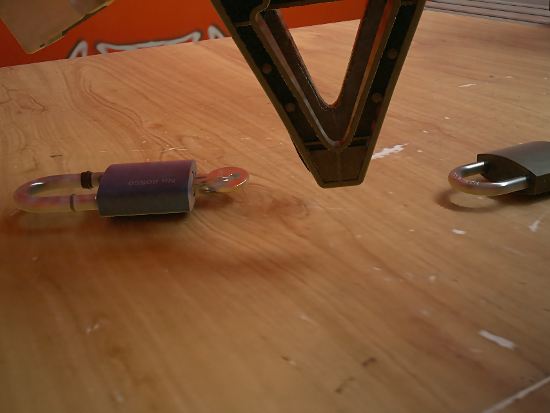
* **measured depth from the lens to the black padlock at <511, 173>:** 0.280 m
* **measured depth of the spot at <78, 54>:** 0.712 m
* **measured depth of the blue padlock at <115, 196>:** 0.270 m
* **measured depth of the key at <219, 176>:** 0.290 m
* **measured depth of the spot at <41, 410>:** 0.173 m
